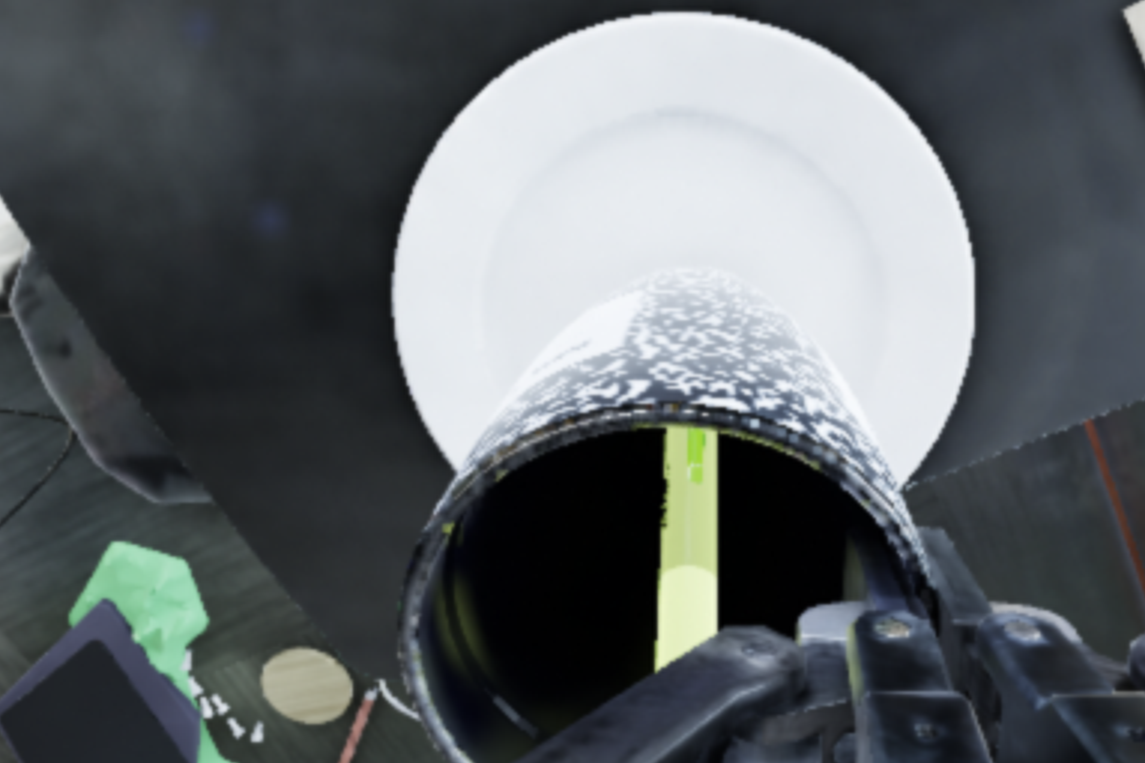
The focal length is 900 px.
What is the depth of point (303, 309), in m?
0.309
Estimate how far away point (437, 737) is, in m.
0.149
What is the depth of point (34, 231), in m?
0.301
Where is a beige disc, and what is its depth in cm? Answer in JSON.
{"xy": [312, 671], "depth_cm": 122.9}
